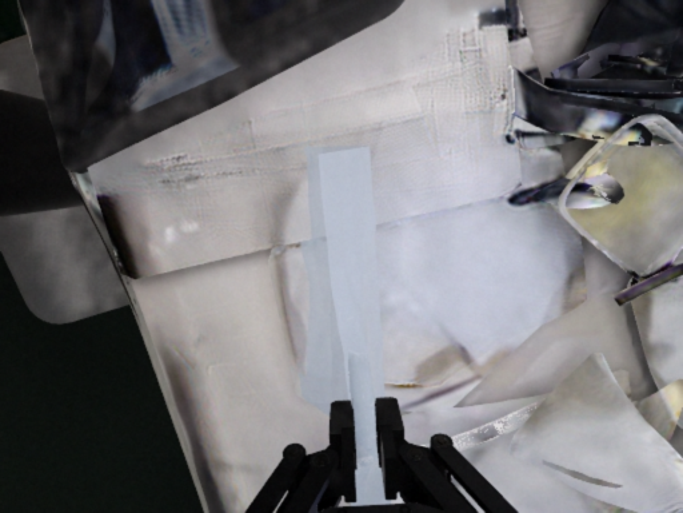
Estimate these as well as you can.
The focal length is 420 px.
(1) In this picture, how far from the camera is the loose black strips at pixel [600, 114] (millimetres)? Tell me briefly.
Solution: Approximately 271 mm.
(2) In this picture, how far from the camera is the spot at [531, 214] (millimetres)? Tell me briefly.
Solution: Approximately 305 mm.
(3) In this picture, how far from the camera is the spot at [110, 116] (millimetres)? Tell me briefly.
Solution: Approximately 238 mm.
(4) In this picture, how far from the camera is the spot at [614, 402] (millimetres)? Tell me briefly.
Solution: Approximately 295 mm.
